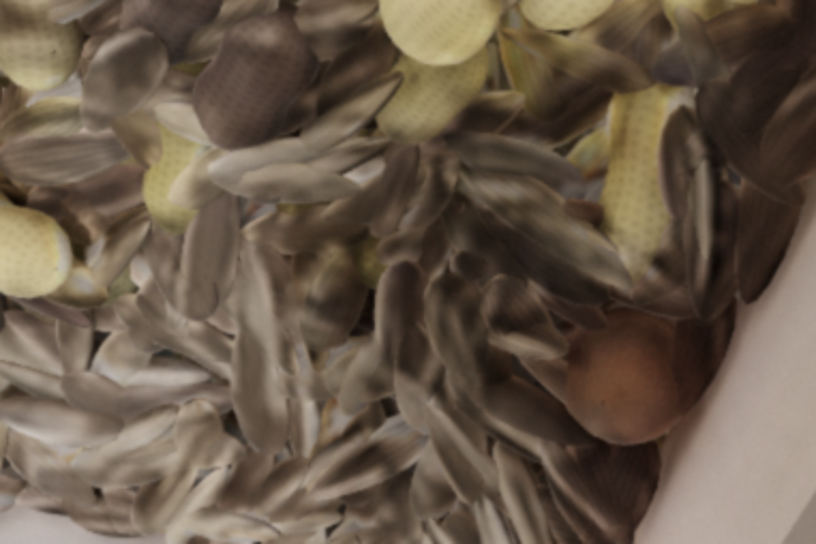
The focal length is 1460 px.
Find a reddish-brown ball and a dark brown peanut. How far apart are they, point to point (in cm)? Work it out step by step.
Reddish-brown ball: at (643, 369), depth ≈ 20.6 cm
Dark brown peanut: at (283, 67), depth ≈ 18.7 cm
Difference in the image plane ≈ 6.1 cm
Depth difference = 20.6 − 18.7 = 1.9 cm
Distance = √(difference in the image plane² + depth difference²) = √(6.1² + 1.9²) = 6.4 cm
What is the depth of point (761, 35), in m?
0.174
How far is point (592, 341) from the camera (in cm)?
20.8
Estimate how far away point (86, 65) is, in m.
0.197
